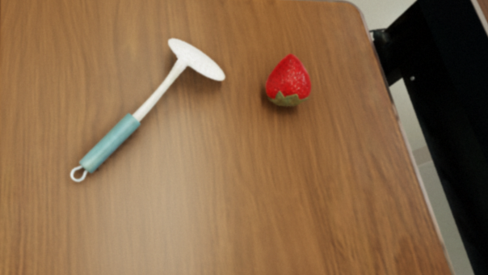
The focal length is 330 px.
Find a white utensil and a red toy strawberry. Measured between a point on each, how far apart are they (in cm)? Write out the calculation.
White utensil: pixel (213, 72), depth ≈ 28.5 cm
Red toy strawberry: pixel (288, 84), depth ≈ 28.6 cm
Difference in the image plane ≈ 6.6 cm
Depth difference = 28.6 - 28.5 = 0.1 cm
Total distance = √(difference in the image plane² + depth difference²) = √(6.6² + 0.1²) = 6.6 cm
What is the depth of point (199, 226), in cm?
26.8
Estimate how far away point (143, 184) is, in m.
0.269
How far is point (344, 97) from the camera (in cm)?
33.9
